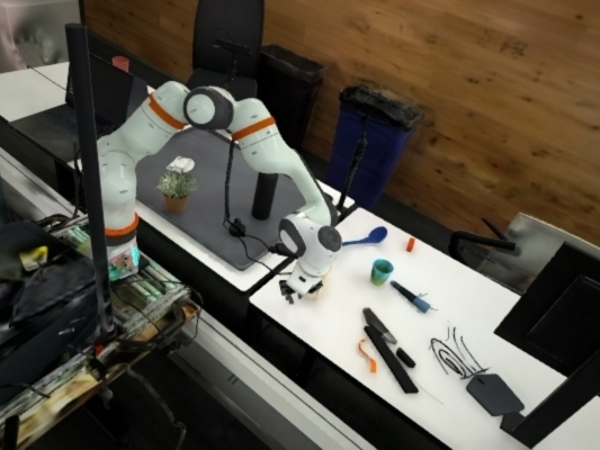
which one closer to camera, the long black bar at column 391, row 358 or the black blue tapered block at column 413, row 299? Reply in plain English.
The long black bar is nearer.
Please give distance of pixel column 100, row 146 from the black blue tapered block at column 413, row 299. Reply in plain English.
Approximately 110 cm.
Which one is farther, camera-wise: the black monitor at column 563, row 303 or the potted plant at column 175, row 199? Reply in plain English.
The farther one is the potted plant.
